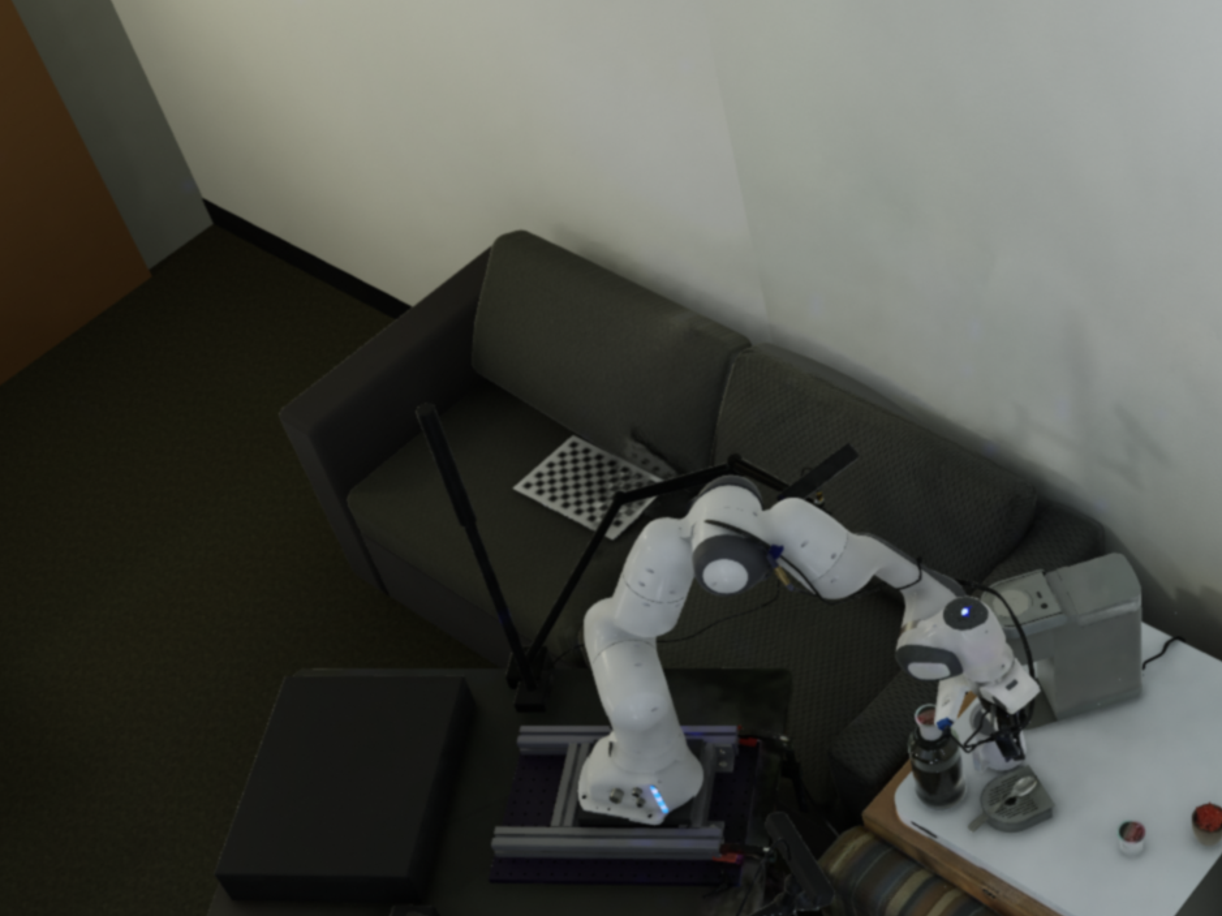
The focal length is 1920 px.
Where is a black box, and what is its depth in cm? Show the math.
Pixel: (327, 812)
Endpoints: (314, 901), (375, 676)
Size in the image = √((375 - 314)² + (901 - 676)²) = 233 px
Actual size ≈ 44.7 cm
Depth = focal length · actual size / size in the image = 1920 · 44.7 / 233 = 368.3 cm
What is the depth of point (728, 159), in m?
3.985
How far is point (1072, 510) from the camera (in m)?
3.922
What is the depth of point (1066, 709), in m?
3.483
